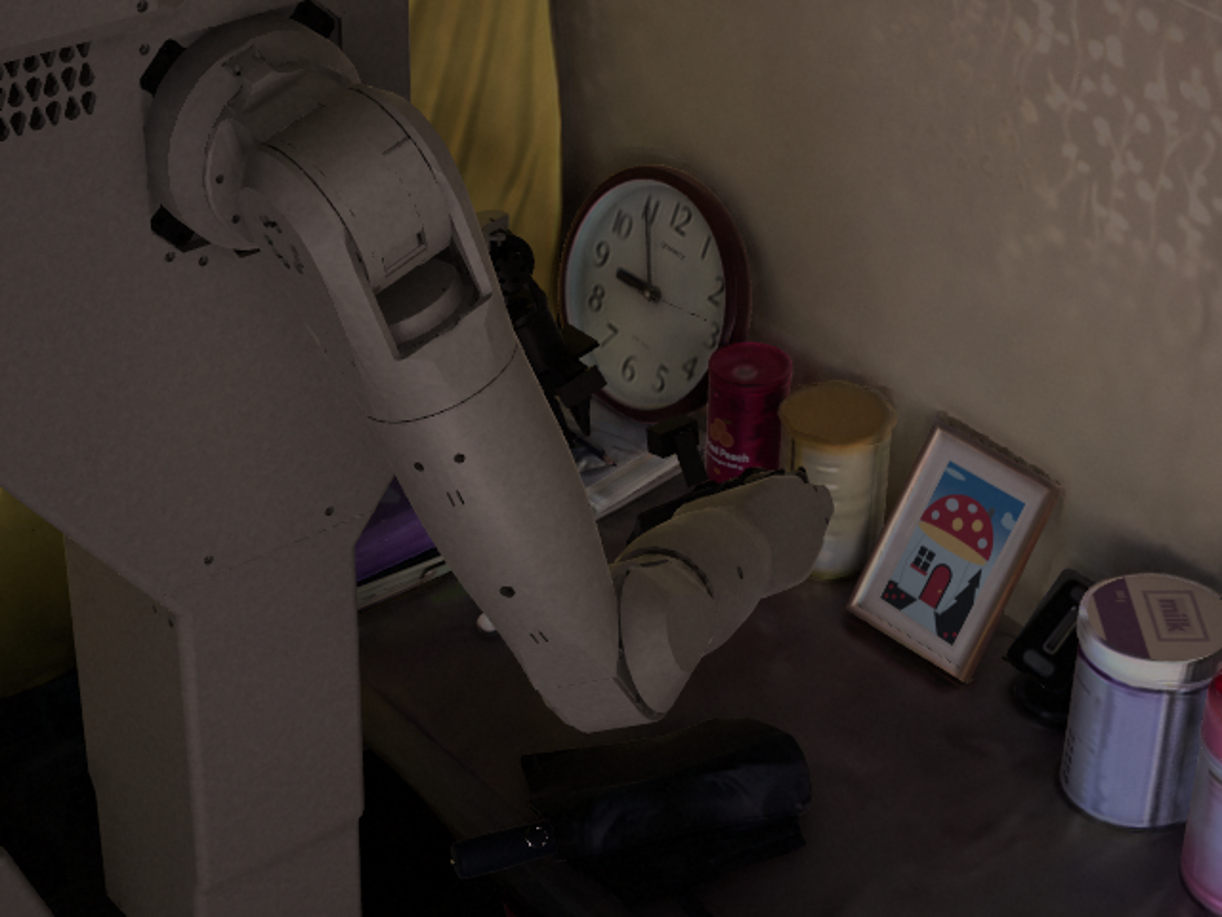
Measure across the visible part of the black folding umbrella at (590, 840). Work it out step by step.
Real size ≈ 31.0 cm
Edges: (454, 867), (811, 798)
Size in pixels = √((811 − 454)² + (867 − 798)²) = 364 px
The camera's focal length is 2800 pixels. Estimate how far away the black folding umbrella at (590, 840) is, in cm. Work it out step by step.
Depth = focal length × real size / size in pixels = 2800 × 31.0 / 364 = 238.5 cm
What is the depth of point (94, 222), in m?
1.825
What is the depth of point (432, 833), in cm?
285.5
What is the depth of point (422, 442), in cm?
182.4
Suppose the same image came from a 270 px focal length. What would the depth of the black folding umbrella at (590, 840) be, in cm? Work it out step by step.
Depth = focal length × real size / size in pixels = 270 × 31.0 / 364 = 23.0 cm
